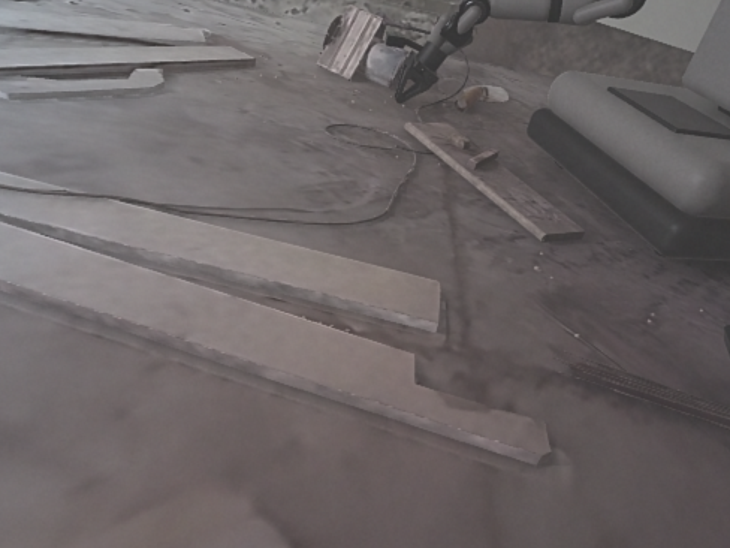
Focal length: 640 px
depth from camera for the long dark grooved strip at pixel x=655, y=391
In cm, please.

The long dark grooved strip at pixel x=655, y=391 appears at a camera distance of 74.3 cm.

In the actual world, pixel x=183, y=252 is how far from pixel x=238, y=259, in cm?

The real-world distance between pixel x=183, y=252 and pixel x=238, y=259 is approximately 6.6 cm.

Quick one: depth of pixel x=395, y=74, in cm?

Along the camera's viewing axis, pixel x=395, y=74 is 153.6 cm out.

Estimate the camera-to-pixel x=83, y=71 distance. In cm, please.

The estimated depth of pixel x=83, y=71 from the camera is 118.7 cm.

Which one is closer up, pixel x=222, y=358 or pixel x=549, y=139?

Comparing how far pixel x=222, y=358 and pixel x=549, y=139 are from the camera, the nearer is pixel x=222, y=358.

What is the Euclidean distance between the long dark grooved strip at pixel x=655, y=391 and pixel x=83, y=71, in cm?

Measured point to point, the long dark grooved strip at pixel x=655, y=391 and pixel x=83, y=71 are 109.7 cm apart.

